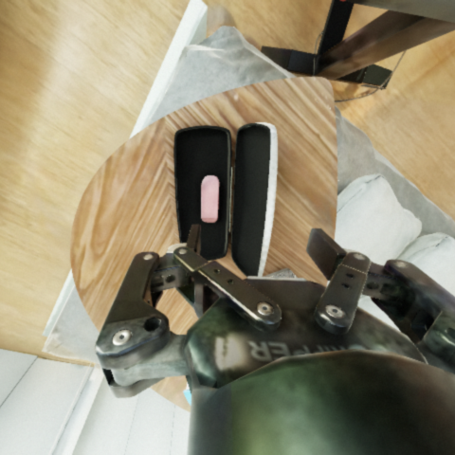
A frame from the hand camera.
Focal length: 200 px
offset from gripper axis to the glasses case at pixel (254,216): right by 1.2 centimeters / down by 1.1 centimeters
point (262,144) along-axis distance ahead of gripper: 4.7 centimeters
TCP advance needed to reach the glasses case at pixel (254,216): 5.2 centimeters
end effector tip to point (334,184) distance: 14.2 centimeters
